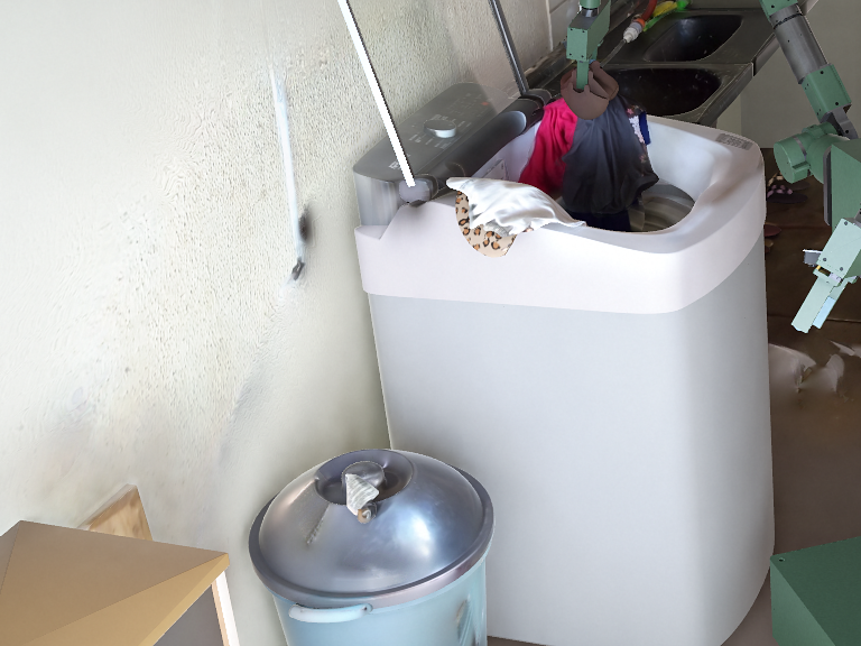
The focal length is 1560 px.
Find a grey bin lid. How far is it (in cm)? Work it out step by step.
Pixel: (375, 506)
Endpoints: (250, 528), (494, 528)
Size in the image = 494 - 250 = 244 px
Physical size ≈ 46.4 cm
Depth = focal length × physical size / size in the image = 1560 × 46.4 / 244 = 296.7 cm
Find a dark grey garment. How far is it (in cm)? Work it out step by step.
Pixel: (590, 172)
Endpoints: (564, 162), (646, 148)
Size in the image = √((646 - 564)² + (162 - 148)²) = 83 px
Physical size ≈ 18.0 cm
Depth = focal length × physical size / size in the image = 1560 × 18.0 / 83 = 338.3 cm
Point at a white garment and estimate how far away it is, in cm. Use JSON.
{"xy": [520, 208], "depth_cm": 284.4}
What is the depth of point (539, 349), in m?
3.00
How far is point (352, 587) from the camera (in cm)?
271.1
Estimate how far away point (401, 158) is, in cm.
296.2
